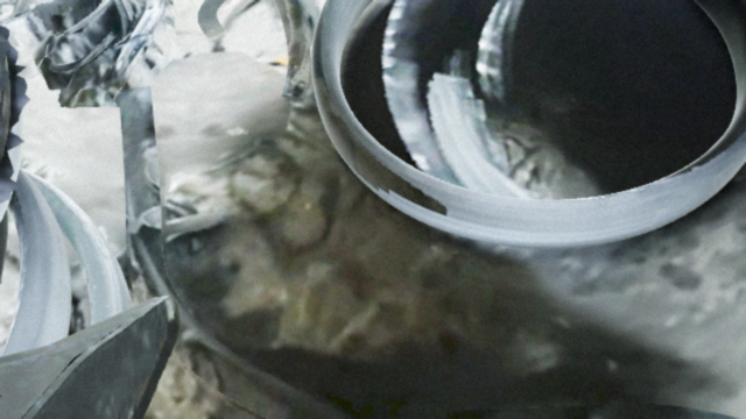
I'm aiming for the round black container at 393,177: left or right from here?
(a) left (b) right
(a) left
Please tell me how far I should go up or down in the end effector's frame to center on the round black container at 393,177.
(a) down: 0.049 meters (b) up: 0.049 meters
(a) down: 0.049 meters
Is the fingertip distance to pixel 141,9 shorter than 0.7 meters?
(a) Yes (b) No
(a) Yes
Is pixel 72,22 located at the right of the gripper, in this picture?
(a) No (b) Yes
(a) No
